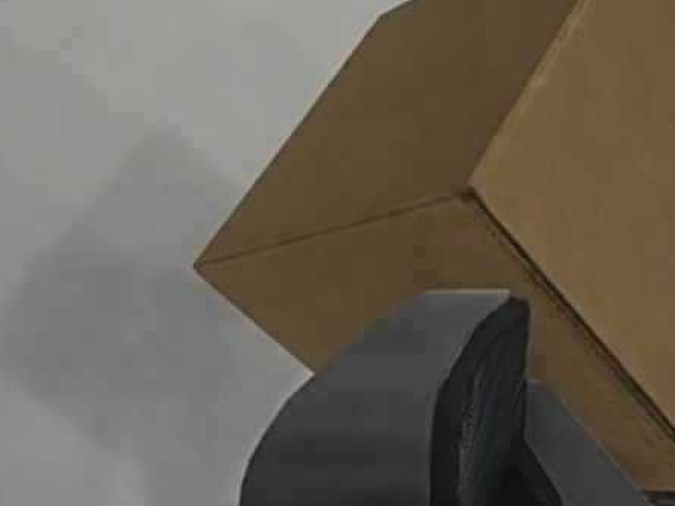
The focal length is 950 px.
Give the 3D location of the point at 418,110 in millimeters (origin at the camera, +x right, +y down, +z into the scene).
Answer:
(15, -25, 171)

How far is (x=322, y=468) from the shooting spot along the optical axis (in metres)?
0.09

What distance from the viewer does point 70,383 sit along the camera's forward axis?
28.0 centimetres

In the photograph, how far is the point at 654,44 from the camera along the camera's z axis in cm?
16.5

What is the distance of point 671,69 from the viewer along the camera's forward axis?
0.17 metres

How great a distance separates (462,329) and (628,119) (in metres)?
0.08

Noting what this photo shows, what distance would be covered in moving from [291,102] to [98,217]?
8.1 cm

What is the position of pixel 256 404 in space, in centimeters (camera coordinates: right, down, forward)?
(-2.5, 4.9, 31.2)

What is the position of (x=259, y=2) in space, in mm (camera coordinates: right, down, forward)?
(-24, -82, 338)

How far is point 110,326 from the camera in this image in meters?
0.29

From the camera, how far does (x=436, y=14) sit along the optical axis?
0.20m

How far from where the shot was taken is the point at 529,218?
14.0 cm

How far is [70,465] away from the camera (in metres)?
0.28

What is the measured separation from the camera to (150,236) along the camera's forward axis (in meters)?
0.30
